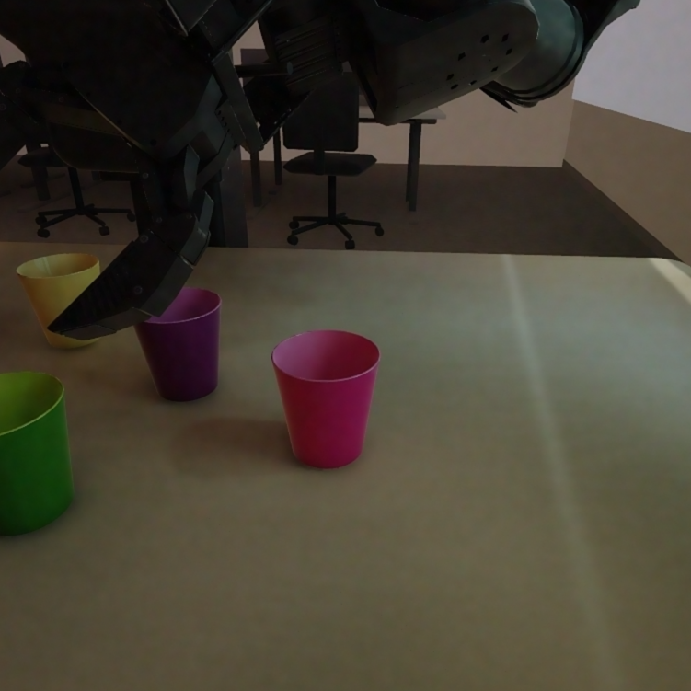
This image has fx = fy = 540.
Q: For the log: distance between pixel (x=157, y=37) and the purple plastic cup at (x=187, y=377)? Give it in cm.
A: 26.1 cm
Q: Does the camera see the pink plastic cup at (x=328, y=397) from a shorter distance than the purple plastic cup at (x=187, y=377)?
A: Yes
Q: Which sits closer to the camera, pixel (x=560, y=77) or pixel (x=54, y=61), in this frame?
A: Pixel (x=54, y=61)
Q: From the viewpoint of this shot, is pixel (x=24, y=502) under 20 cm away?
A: No
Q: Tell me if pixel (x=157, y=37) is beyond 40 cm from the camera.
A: No
